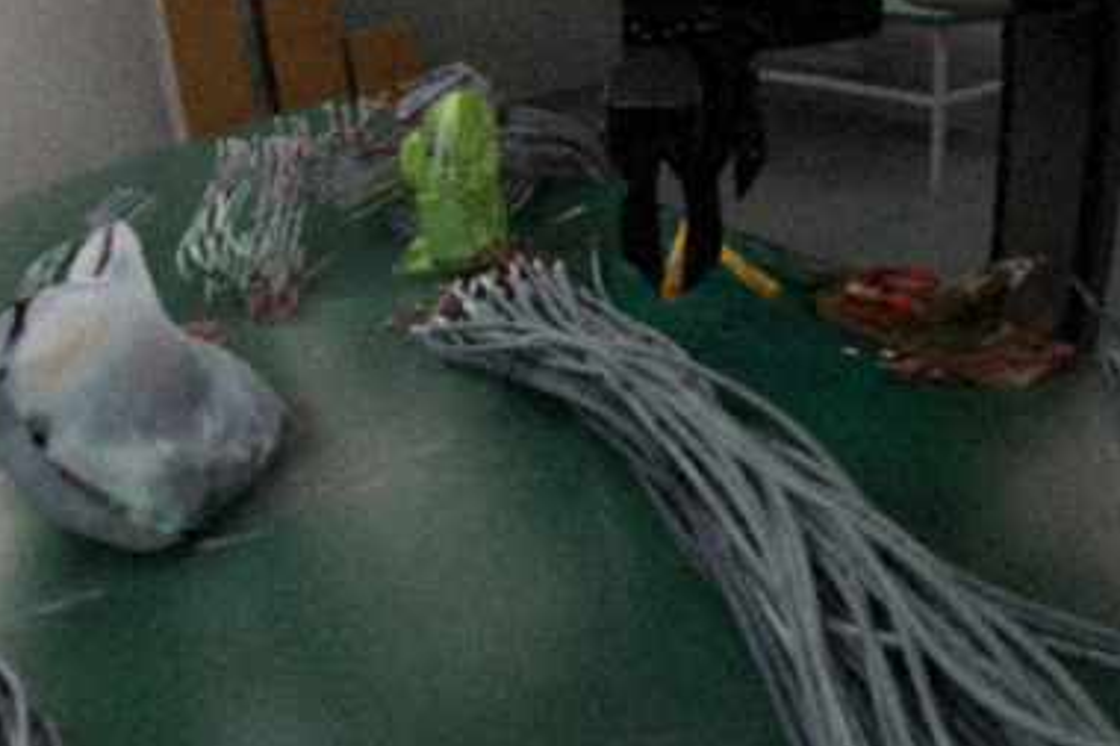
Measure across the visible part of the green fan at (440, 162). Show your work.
Real span ~ 17.1 cm
Edges: (434, 100), (453, 270)
Apparent span = sqrt((453 - 434)**2 + (270 - 100)**2) = 171 px
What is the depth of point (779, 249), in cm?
76.1
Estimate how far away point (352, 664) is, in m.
0.34
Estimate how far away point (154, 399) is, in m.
0.44
